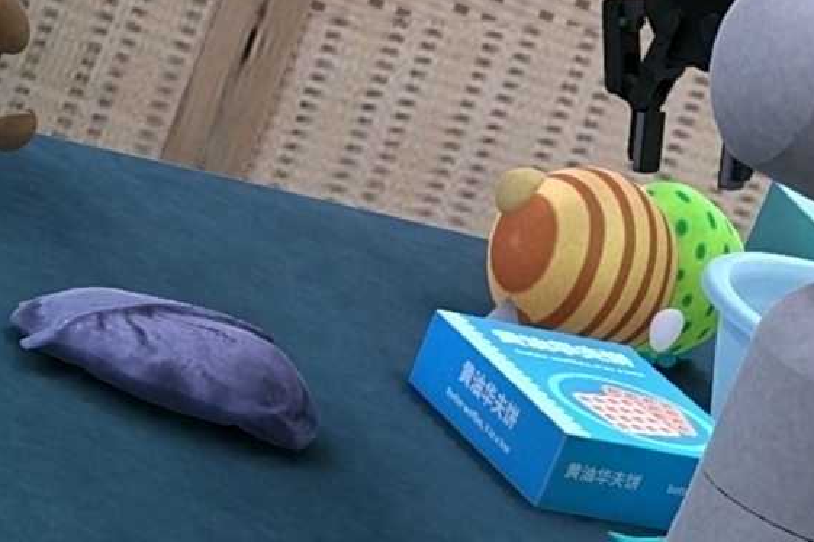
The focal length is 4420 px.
estimated 3D distance, the blue waffle box at (591, 413) to the purple cloth at (228, 389): 0.8 ft
the purple cloth at (228, 389) depth value: 7.3 ft
the purple cloth at (228, 389) long side: 0.5 ft
the blue waffle box at (591, 413) depth: 7.8 ft
